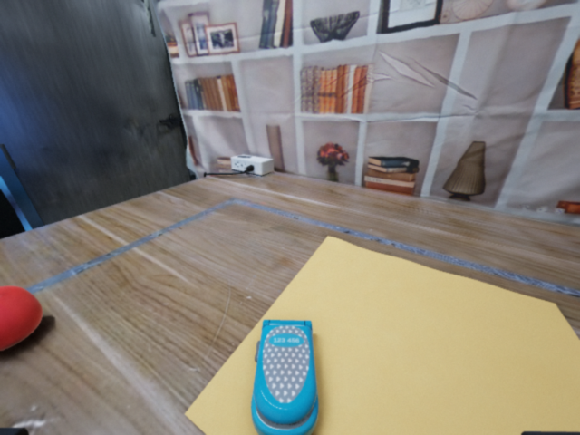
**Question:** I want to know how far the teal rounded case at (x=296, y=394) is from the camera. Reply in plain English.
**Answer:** Looks like 16.8cm.

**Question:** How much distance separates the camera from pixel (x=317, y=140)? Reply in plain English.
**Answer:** 66.7cm or so.

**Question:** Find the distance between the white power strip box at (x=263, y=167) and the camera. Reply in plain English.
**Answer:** Maybe 74.1cm.

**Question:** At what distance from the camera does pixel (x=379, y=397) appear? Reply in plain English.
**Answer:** 19.1cm.

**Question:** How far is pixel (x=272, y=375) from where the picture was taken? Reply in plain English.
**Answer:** Approximately 17.9cm.

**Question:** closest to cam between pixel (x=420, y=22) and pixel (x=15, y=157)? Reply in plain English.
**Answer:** Pretty sure it's pixel (x=420, y=22).

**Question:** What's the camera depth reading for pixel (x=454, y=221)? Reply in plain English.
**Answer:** Around 47.7cm.

